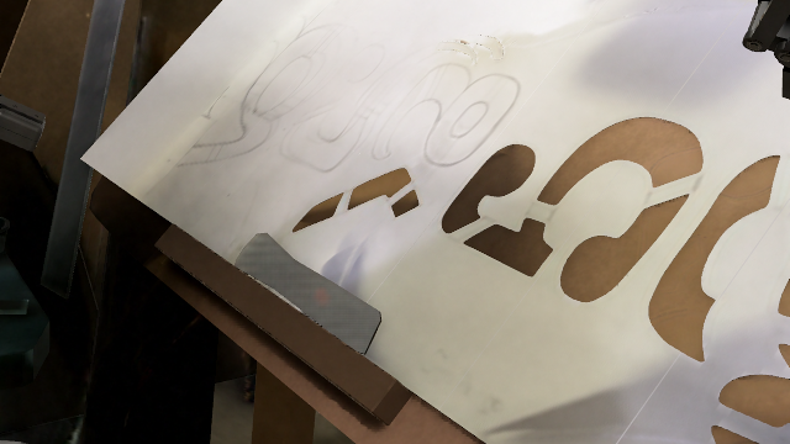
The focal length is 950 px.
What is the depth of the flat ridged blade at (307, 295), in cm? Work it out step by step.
Actual size ≈ 2.6 cm
Edge pixels: (299, 308), (322, 275)
Size in the image = sqrt((322 - 299)^2 + (308 - 275)^2) = 40 px
Depth = focal length * actual size / size in the image = 950 * 2.6 / 40 = 61.8 cm
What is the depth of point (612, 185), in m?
0.54
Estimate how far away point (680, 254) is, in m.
0.49
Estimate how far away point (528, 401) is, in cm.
48.6
